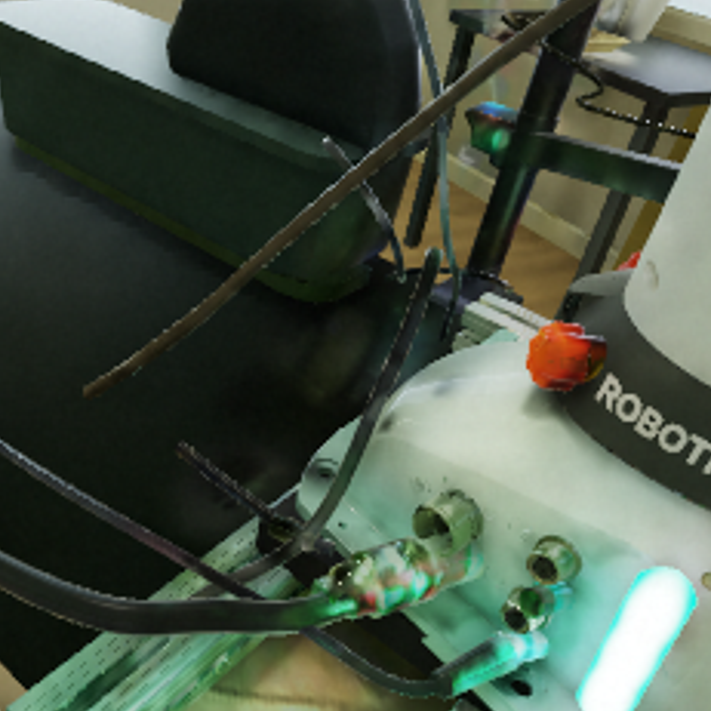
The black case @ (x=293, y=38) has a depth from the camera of 55.9 cm.
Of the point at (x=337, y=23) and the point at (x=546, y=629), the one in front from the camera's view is the point at (x=546, y=629).
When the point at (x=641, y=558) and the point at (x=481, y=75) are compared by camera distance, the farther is the point at (x=481, y=75).
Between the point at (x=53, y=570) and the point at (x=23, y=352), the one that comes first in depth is the point at (x=53, y=570).
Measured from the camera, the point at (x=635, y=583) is 26.6 cm away.
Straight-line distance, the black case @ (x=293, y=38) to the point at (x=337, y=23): 3.7 cm.
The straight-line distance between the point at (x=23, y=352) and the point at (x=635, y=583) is 40.7 cm.
